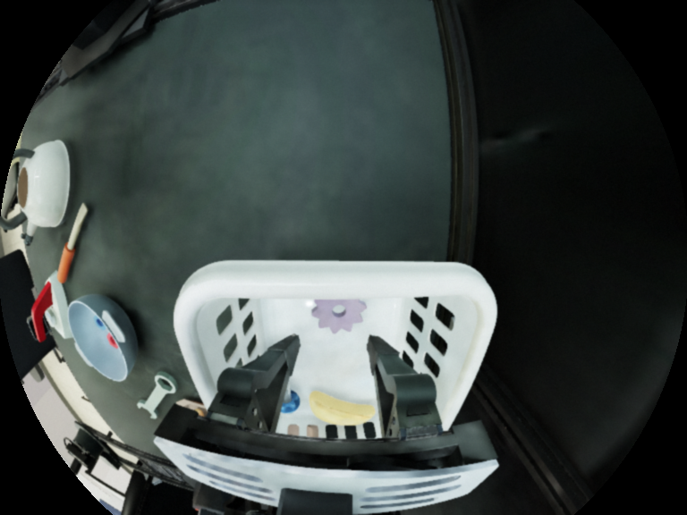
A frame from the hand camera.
depth at the grey bowl near (98, 357): 18.9 centimeters.
viewer distance to the pale green toy near (159, 395): 24.4 centimeters.
the yellow toy near (343, 416) vs pixel (569, 144) farther: The yellow toy near (343, 416).
line length the grey bowl near (98, 357) to the purple gear near (331, 320): 35.1 centimeters.
